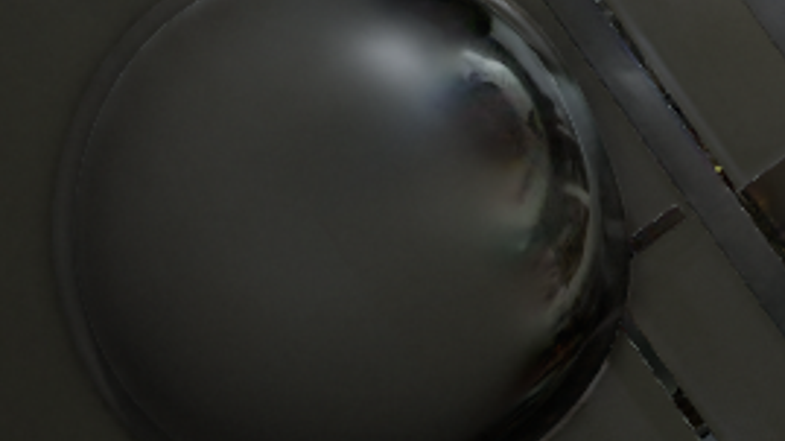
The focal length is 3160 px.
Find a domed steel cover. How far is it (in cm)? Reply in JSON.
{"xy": [226, 211], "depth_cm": 188.0}
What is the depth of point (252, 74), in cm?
189.0
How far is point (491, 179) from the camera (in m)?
1.884
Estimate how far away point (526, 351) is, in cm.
190.2
